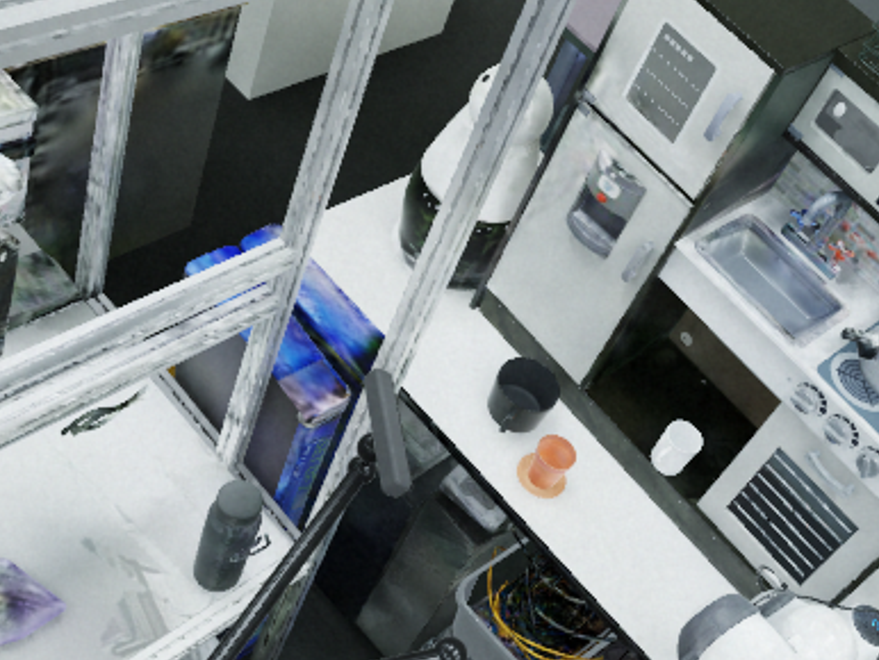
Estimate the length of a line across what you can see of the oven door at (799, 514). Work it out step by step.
Actual size: about 28.2 cm
Opposite edges: (738, 453), (858, 573)
Apparent size = sqrt((858 - 738)^2 + (573 - 453)^2) = 170 px
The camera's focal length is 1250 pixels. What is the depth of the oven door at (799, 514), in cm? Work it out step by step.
Depth = focal length * actual size / apparent size = 1250 * 28.2 / 170 = 207.4 cm
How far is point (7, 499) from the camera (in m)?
2.080
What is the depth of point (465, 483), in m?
2.539
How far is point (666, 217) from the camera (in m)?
2.117
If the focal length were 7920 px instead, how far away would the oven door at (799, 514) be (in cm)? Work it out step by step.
Depth = focal length * actual size / apparent size = 7920 * 28.2 / 170 = 1313.8 cm
